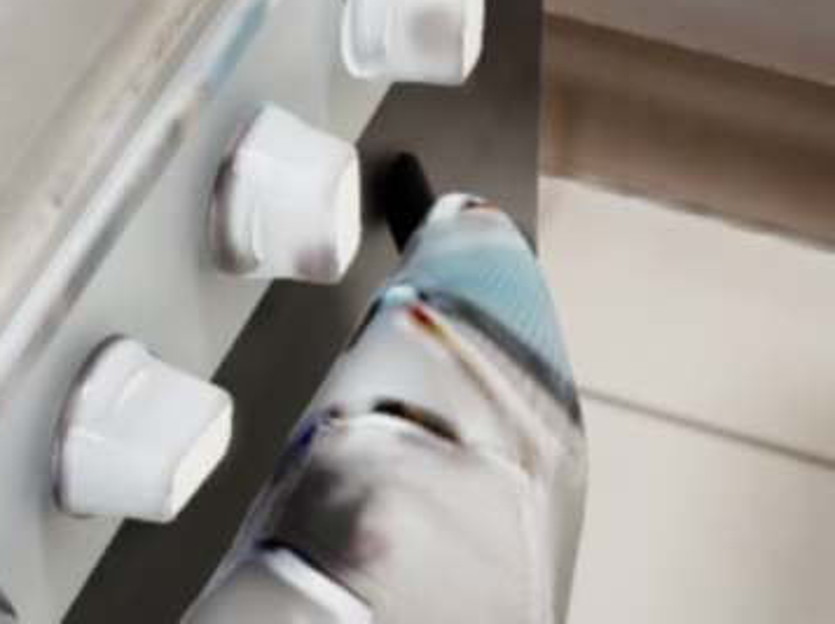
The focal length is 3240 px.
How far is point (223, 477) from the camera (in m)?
0.72
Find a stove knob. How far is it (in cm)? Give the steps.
Position in the image: (118, 447)
Edge pixels: (87, 520), (177, 366)
Size in the image = √((177 − 87)² + (520 − 366)²) = 178 px
Physical size ≈ 3.4 cm
Depth = focal length × physical size / size in the image = 3240 × 3.4 / 178 = 61.9 cm
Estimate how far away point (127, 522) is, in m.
0.67
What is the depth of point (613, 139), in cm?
168.7
